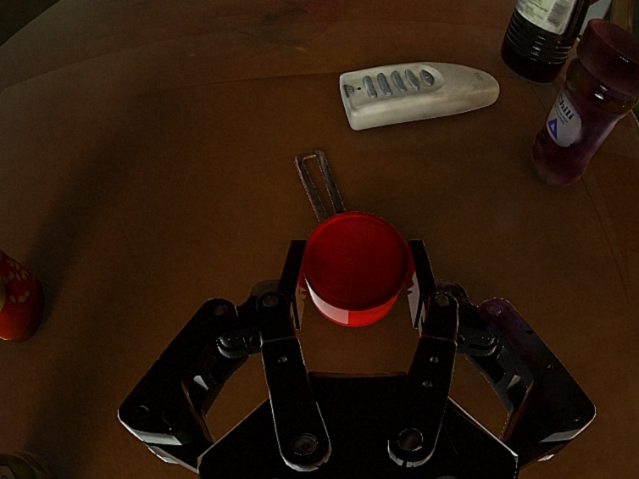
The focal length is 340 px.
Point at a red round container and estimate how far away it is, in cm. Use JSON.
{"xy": [356, 277], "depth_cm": 14.7}
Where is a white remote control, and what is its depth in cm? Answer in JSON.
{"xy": [368, 101], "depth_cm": 23.2}
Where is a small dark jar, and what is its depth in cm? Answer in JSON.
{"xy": [559, 141], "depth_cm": 19.1}
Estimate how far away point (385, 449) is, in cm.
6.7
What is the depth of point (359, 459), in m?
0.065
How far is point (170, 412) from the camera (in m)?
0.072
